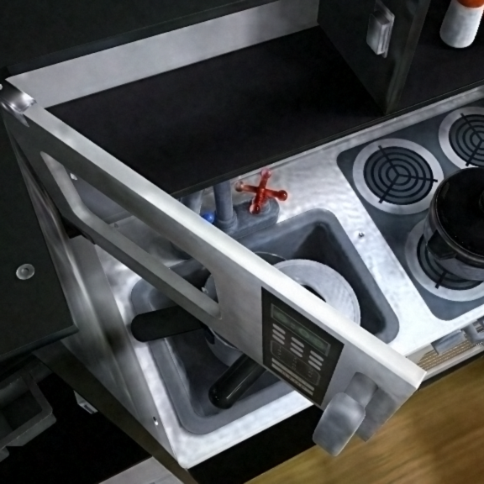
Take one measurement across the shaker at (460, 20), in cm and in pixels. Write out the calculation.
True size ≈ 3.3 cm
Edges: (445, 15), (478, 26)
Apparent size = √((478 - 445)² + (26 - 15)²) = 35 px
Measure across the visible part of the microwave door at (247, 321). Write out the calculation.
True size ≈ 27.0 cm
Edges: (38, 177), (388, 419)
Apparent size = √((388 - 38)² + (419 - 177)²) = 426 px
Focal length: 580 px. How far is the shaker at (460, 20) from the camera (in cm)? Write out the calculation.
Distance from the camera = focal length · true size / apparent size = 580 · 3.3 / 35 = 54.7 cm
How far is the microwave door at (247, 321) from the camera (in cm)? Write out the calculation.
Distance from the camera = focal length · true size / apparent size = 580 · 27.0 / 426 = 36.8 cm
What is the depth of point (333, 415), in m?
0.275
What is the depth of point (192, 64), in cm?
52.9
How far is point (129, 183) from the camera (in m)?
0.290
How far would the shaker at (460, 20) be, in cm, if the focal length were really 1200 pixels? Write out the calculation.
Distance from the camera = focal length · true size / apparent size = 1200 · 3.3 / 35 = 113.1 cm
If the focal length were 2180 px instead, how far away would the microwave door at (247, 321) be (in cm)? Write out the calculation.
Distance from the camera = focal length · true size / apparent size = 2180 · 27.0 / 426 = 138.2 cm
